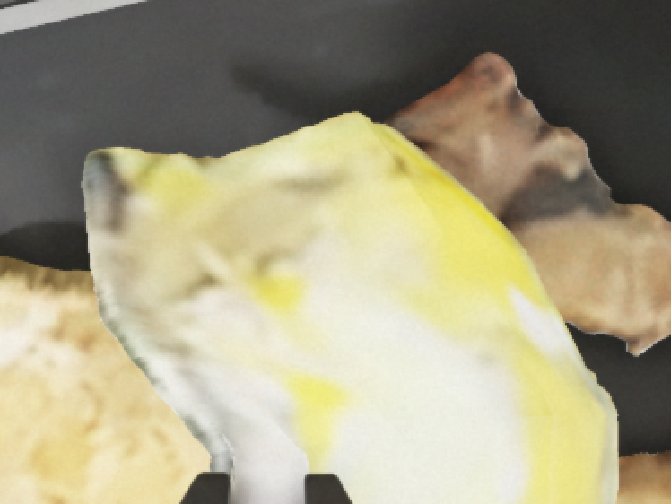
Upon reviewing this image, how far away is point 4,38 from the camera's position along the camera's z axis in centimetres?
21.6

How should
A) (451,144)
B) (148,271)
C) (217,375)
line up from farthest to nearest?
1. (451,144)
2. (148,271)
3. (217,375)

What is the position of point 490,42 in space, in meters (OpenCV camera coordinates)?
(0.034, -0.046, 0.236)

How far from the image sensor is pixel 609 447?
0.674 ft

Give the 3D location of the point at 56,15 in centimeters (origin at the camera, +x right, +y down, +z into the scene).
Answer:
(-5.4, -4.6, 20.5)

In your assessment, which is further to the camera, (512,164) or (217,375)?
(512,164)

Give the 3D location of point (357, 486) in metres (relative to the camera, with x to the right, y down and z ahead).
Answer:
(0.003, 0.033, 0.151)

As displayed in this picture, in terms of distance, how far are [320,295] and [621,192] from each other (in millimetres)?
95

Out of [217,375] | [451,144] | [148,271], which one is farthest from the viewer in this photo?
[451,144]

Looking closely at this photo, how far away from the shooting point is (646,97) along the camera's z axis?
0.245m

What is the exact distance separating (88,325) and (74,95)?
0.049 metres

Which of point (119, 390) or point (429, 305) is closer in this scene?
point (429, 305)

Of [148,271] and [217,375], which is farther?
[148,271]

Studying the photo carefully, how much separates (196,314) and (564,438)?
6.8 cm

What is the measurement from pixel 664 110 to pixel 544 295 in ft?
0.194

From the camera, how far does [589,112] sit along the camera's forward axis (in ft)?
0.795

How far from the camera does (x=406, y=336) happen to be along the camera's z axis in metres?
0.181

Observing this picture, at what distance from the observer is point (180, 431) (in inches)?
8.36

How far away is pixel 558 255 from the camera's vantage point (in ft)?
0.782

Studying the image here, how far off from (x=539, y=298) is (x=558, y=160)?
37 mm

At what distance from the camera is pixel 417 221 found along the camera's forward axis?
0.199 metres

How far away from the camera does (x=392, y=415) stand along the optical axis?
0.165 meters

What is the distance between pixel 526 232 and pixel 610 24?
0.165ft
